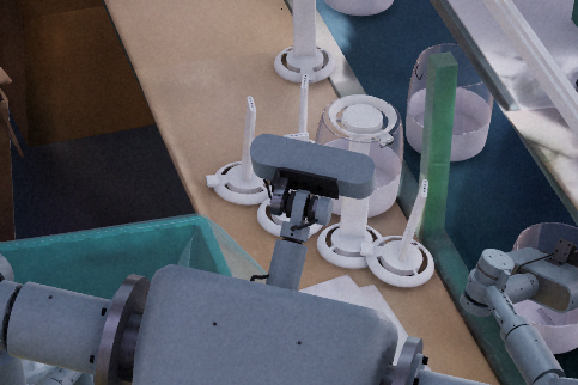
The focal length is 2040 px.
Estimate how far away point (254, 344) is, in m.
2.36
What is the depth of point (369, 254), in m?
3.46
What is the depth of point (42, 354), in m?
2.44
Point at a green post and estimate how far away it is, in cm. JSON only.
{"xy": [439, 140], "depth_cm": 338.3}
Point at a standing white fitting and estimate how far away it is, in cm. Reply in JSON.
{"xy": [347, 251], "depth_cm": 348.2}
